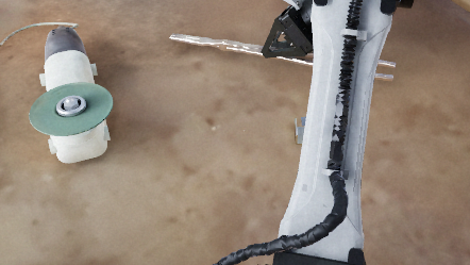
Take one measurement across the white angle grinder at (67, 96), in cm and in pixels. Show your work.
True size: about 8.4 cm
Edge pixels: (28, 117), (94, 83)
Size in pixels = sqrt((94 - 28)^2 + (117 - 83)^2) = 74 px
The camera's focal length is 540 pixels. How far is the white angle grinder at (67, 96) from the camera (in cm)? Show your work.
Distance = focal length * true size / size in pixels = 540 * 8.4 / 74 = 61.3 cm
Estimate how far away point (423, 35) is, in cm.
92.5
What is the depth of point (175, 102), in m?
0.768
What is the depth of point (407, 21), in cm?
95.9
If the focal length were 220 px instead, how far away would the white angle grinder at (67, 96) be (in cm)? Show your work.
Distance = focal length * true size / size in pixels = 220 * 8.4 / 74 = 25.0 cm
